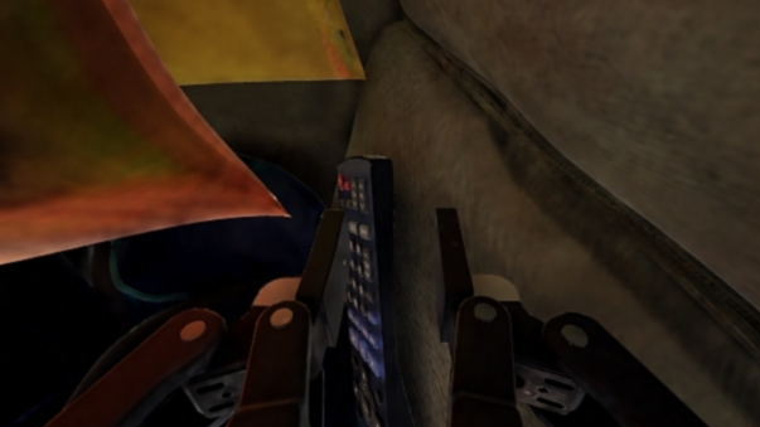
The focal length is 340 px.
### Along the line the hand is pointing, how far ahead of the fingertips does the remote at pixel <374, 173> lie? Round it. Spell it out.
Two centimetres.

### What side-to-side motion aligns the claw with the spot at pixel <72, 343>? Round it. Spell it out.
Left eighteen centimetres.

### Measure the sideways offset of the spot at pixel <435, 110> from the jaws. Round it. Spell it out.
Right two centimetres.

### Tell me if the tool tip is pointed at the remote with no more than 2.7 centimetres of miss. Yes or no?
Yes.

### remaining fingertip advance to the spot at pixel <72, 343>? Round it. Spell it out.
Two centimetres.

